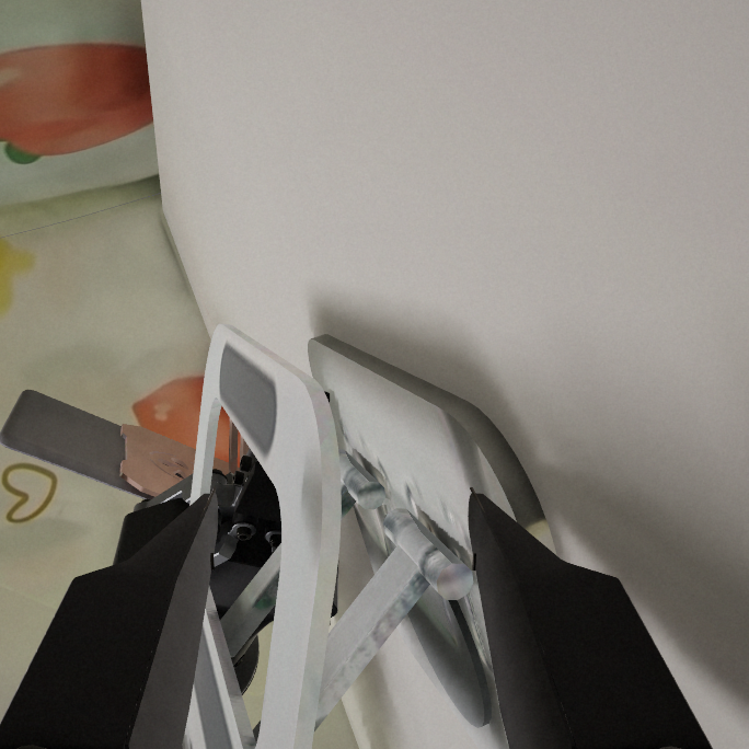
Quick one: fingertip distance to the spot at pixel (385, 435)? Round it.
approximately 3 in
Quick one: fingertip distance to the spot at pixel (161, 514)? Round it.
approximately 8 in
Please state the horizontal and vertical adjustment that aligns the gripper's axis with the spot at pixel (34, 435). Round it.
left by 8 in and down by 6 in
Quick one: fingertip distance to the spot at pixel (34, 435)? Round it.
approximately 17 in
